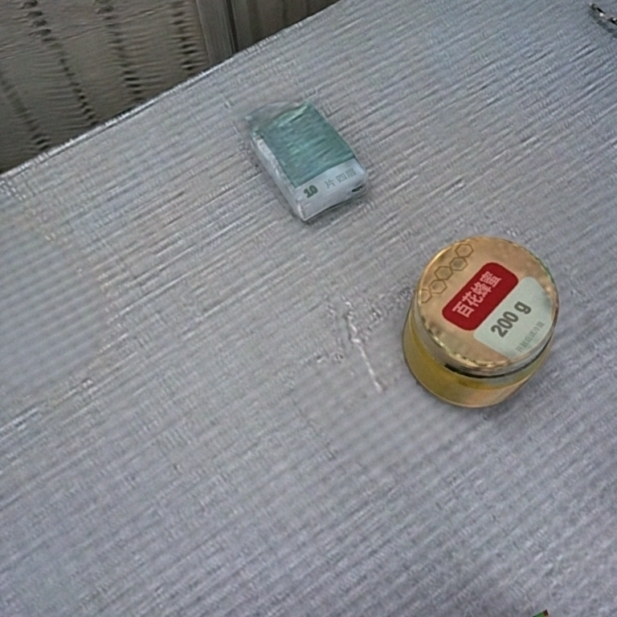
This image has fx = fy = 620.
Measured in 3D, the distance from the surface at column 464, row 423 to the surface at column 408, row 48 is 31 centimetres.
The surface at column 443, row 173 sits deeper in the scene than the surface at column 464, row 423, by 7 centimetres.
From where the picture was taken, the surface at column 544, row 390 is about 39 centimetres away.
